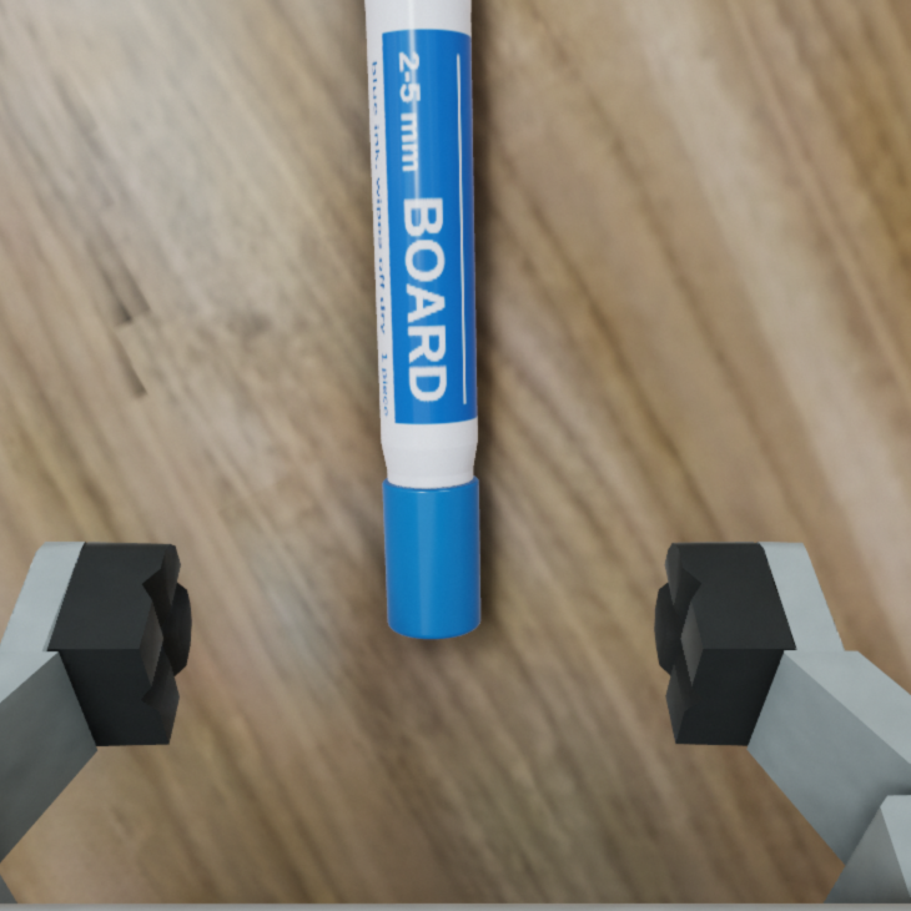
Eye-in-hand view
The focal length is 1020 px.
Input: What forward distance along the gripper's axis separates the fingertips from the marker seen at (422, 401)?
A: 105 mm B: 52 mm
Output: B: 52 mm
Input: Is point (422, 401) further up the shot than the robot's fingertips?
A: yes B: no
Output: A: yes
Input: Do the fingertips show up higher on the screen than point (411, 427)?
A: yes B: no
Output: B: no
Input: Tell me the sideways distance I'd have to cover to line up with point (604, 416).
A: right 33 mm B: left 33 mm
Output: A: right 33 mm
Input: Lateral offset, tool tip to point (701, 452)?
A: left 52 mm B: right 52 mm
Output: B: right 52 mm
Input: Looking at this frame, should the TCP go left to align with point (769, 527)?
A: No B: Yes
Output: A: No
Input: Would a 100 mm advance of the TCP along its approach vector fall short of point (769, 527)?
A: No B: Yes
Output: A: No
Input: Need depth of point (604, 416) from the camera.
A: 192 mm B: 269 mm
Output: A: 192 mm
